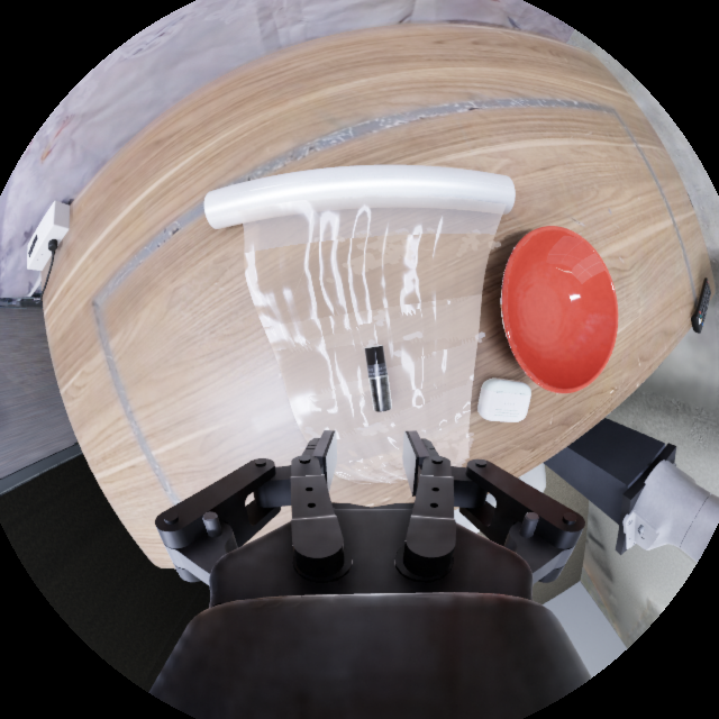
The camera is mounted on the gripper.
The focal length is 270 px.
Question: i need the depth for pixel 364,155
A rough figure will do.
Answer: 24cm

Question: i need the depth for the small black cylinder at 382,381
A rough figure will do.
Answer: 25cm

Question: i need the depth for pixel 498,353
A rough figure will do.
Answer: 26cm

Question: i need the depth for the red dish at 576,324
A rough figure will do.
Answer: 24cm

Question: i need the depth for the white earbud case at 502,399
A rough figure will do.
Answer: 25cm

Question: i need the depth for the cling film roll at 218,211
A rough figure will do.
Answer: 21cm

